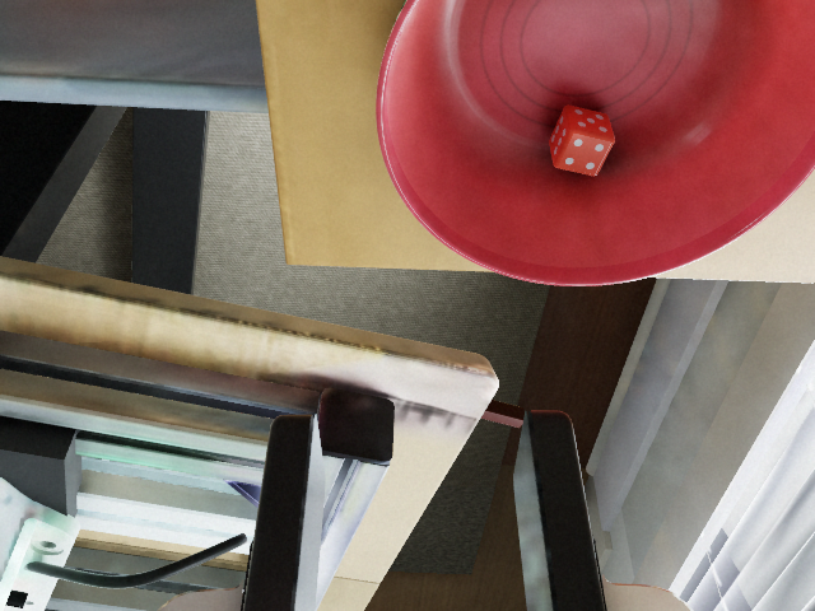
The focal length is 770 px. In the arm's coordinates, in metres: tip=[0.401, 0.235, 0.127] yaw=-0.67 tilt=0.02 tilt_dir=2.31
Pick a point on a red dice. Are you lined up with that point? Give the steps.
Red dice: at (578, 141)
Spot straight below the gripper: (424, 40)
Offset right in the picture ≈ 0.048 m
Offset up in the picture ≈ -0.026 m
Picture right, in the arm's axes = (cos(yaw), sin(yaw)) = (cos(-0.67), sin(-0.67)) = (0.784, -0.621)
Picture up, in the arm's axes = (-sin(yaw), cos(yaw)) = (0.621, 0.784)
Move = offset right · picture right + offset up · picture up = 0.048 · (0.784, -0.621) + (-0.026) · (0.621, 0.784) = (0.021, -0.050) m
Goal = tip + move = (0.401, 0.235) + (0.021, -0.050) = (0.422, 0.185) m
Length of the move = √(0.021² + (-0.050)²) = 0.054 m
Lined up (within 0.02 m)? 0.054 ≥ 0.02, so no
